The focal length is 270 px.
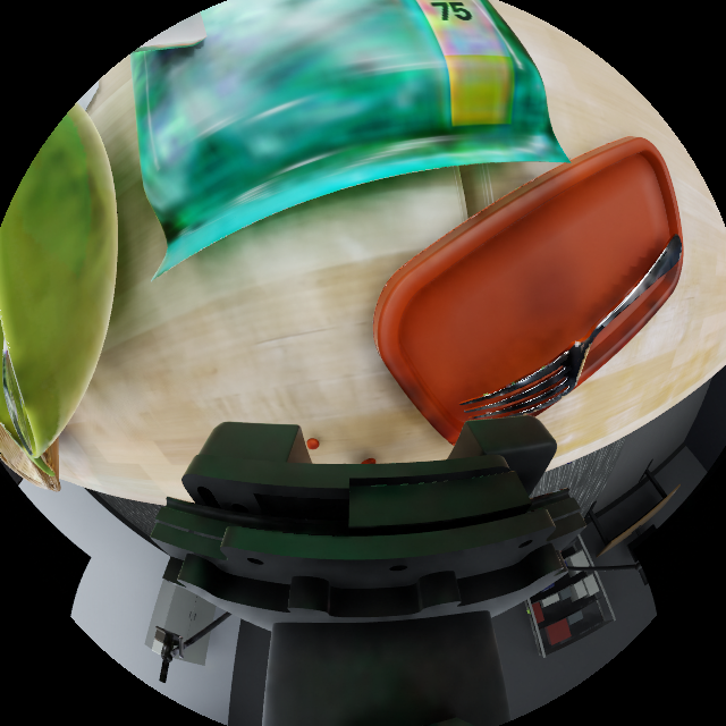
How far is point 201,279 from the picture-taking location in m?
0.11

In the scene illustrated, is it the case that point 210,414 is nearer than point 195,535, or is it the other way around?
point 195,535

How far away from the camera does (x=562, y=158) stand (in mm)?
61

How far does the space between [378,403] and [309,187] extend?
10.8cm

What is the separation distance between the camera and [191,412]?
144mm

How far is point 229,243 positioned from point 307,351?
6.3 cm

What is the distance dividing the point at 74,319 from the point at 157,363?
84 mm

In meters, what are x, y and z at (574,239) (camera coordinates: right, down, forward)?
(0.109, -0.063, 0.096)

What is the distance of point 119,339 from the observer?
118 mm

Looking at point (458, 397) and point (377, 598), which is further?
point (458, 397)

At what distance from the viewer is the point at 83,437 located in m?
0.17

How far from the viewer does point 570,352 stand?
96mm

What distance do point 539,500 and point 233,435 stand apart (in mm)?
61

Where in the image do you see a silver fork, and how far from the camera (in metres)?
[574, 355], 0.097 metres

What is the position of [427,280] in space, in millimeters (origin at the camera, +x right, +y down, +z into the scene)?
(25, -32, 98)

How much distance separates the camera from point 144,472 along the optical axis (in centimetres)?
18.2

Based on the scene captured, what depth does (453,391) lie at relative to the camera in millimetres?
136

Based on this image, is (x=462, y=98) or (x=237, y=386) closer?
(x=462, y=98)
